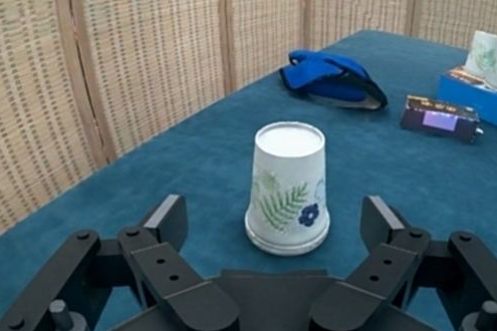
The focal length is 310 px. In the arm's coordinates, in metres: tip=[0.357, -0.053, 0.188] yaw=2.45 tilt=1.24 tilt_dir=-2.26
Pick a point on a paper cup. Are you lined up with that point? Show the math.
Paper cup: at (287, 172)
Going straight down, the gripper lands at: (275, 303)
Error right in the image ≈ 0.009 m
Error up in the image ≈ 0.053 m
Image right, in the arm's axes = (cos(yaw), sin(yaw)) = (cos(2.45), sin(2.45)) = (-0.770, 0.638)
Image up, in the arm's axes = (-sin(yaw), cos(yaw)) = (-0.638, -0.770)
Move = error right × image right + error up × image up = 0.009 × (-0.770, 0.638) + 0.053 × (-0.638, -0.770) = (-0.041, -0.035) m
Goal = tip + move = (0.357, -0.053) + (-0.041, -0.035) = (0.316, -0.088) m
Distance to move = √((-0.041)² + (-0.035)²) = 0.054 m
Lined up (within 0.02 m)? 0.054 ≥ 0.02, so no
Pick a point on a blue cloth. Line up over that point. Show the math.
Blue cloth: at (332, 84)
Going straight down, the gripper lands at: (275, 303)
Error right in the image ≈ 0.091 m
Error up in the image ≈ 0.346 m
Image right, in the arm's axes = (cos(yaw), sin(yaw)) = (cos(2.45), sin(2.45)) = (-0.770, 0.638)
Image up, in the arm's axes = (-sin(yaw), cos(yaw)) = (-0.638, -0.770)
Move = error right × image right + error up × image up = 0.091 × (-0.770, 0.638) + 0.346 × (-0.638, -0.770) = (-0.291, -0.208) m
Goal = tip + move = (0.357, -0.053) + (-0.291, -0.208) = (0.066, -0.261) m
Distance to move = √((-0.291)² + (-0.208)²) = 0.358 m
Lined up before the move (within 0.02 m)? 0.358 ≥ 0.02, so no
